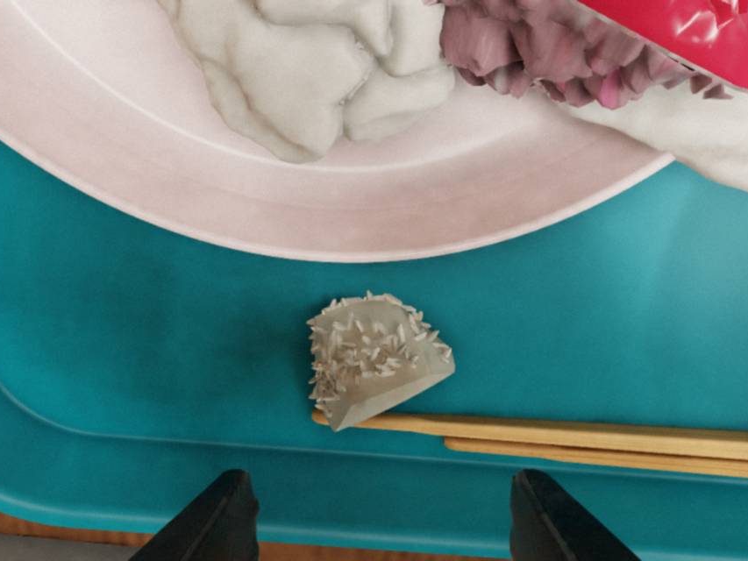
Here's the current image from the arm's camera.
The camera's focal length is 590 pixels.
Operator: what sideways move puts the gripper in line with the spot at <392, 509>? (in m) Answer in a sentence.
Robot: I'd say 0.003 m to the right.
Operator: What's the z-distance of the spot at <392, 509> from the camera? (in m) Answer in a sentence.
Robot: The camera is 0.159 m from the spot at <392, 509>.
